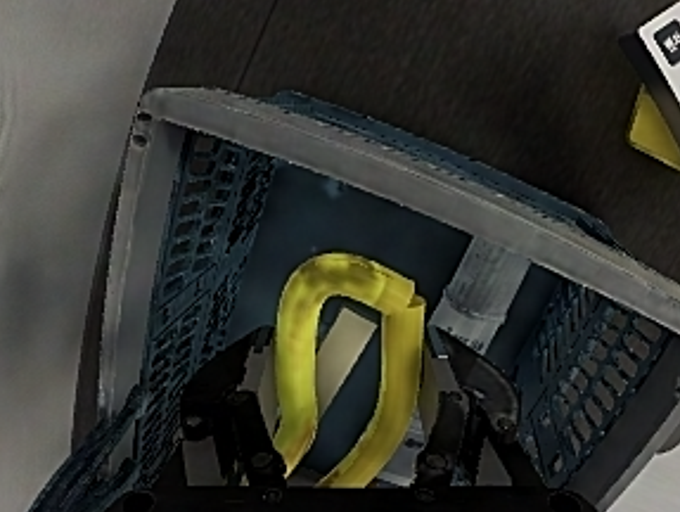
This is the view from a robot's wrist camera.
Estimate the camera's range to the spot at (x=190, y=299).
21.5 cm.
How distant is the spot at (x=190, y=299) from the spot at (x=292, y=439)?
9.0 cm.
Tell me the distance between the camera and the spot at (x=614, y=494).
14.0 cm.
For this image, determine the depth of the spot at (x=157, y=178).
14.6 cm.
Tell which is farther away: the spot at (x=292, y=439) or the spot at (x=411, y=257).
The spot at (x=411, y=257).
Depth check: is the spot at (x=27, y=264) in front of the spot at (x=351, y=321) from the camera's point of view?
No.
